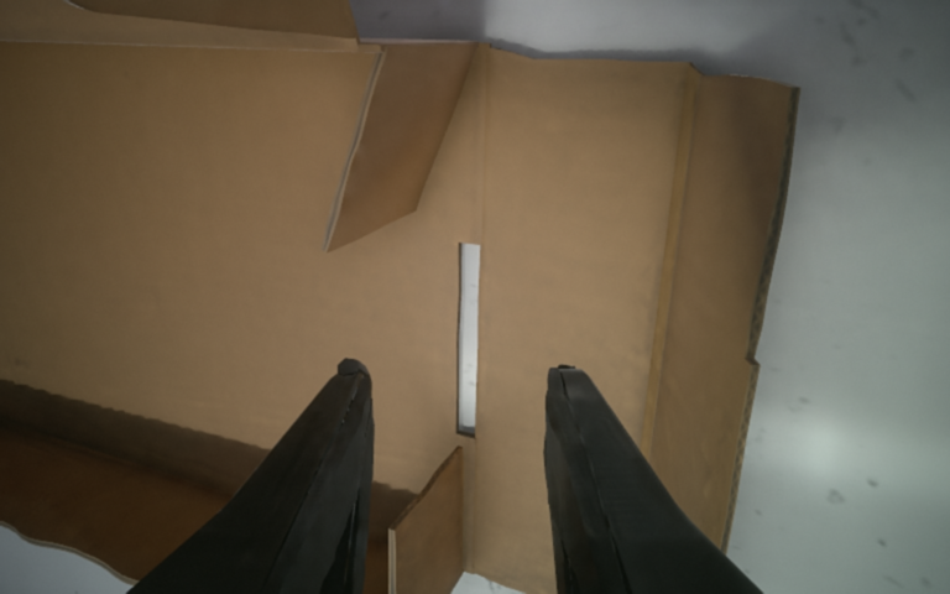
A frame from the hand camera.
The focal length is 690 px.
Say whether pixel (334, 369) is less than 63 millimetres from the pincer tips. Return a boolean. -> False
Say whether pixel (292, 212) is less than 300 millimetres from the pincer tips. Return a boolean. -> True
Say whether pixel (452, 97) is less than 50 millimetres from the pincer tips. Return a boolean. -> False
